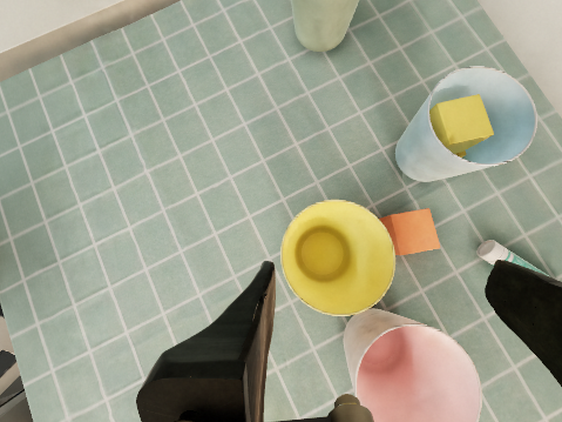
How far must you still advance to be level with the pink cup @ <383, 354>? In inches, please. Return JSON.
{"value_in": 2.6}
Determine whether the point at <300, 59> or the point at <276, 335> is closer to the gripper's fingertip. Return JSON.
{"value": "point at <276, 335>"}
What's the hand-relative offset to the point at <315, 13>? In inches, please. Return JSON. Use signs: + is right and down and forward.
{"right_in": -1.0, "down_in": -6.4, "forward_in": 6.7}
